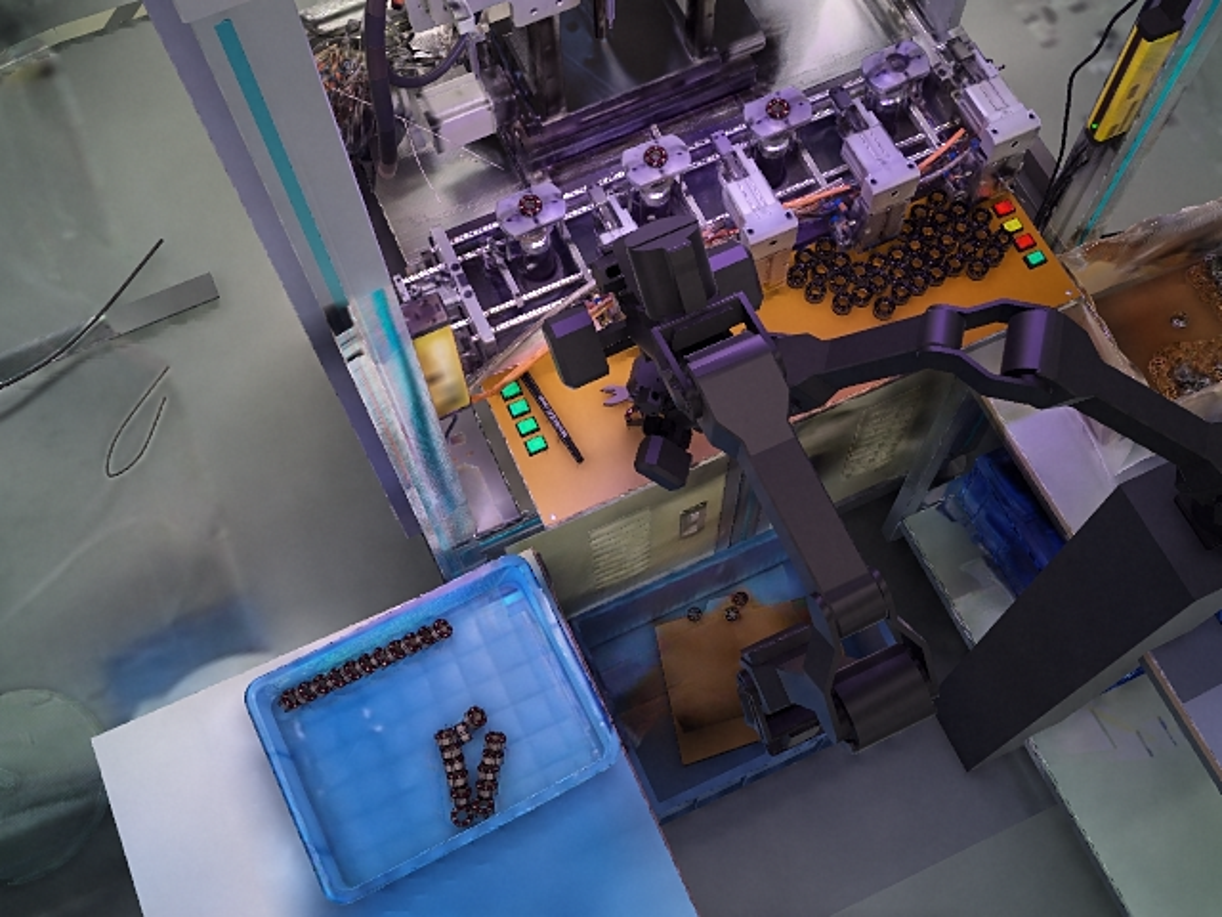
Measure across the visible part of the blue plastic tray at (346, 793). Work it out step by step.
Actual size ≈ 38.3 cm
Edge pixels: (284, 799), (576, 653)
Size in pixels = √((576 − 284)² + (799 − 653)²) = 326 px
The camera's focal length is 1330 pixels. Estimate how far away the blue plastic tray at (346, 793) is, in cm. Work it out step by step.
Distance from the camera = focal length × actual size ÷ size in pixels = 1330 × 38.3 ÷ 326 = 156.3 cm
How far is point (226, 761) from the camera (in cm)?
163.5
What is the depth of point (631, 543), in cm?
202.9
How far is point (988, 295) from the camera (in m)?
1.618
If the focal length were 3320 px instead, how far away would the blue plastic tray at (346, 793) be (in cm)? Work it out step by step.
Distance from the camera = focal length × actual size ÷ size in pixels = 3320 × 38.3 ÷ 326 = 390.0 cm
